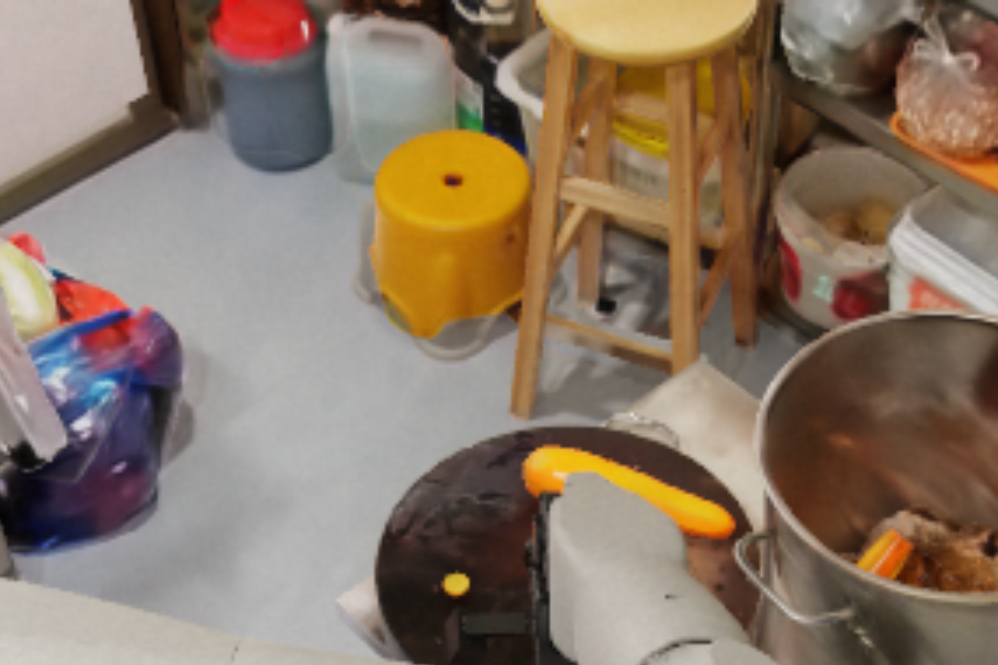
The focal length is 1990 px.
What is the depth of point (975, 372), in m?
1.704
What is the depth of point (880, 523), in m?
1.810
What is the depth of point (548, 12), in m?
2.505
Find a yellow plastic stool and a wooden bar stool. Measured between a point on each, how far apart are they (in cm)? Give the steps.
Yellow plastic stool: at (439, 194), depth ≈ 302.0 cm
Wooden bar stool: at (642, 36), depth ≈ 246.7 cm
Offset in the image plane ≈ 30.7 cm
Depth offset = 302.0 - 246.7 = 55.3 cm
Total distance = sqrt(offset in the image plane^2 + depth offset^2) = sqrt(30.7^2 + 55.3^2) = 63.3 cm
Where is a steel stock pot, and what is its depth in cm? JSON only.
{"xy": [996, 442], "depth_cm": 175.3}
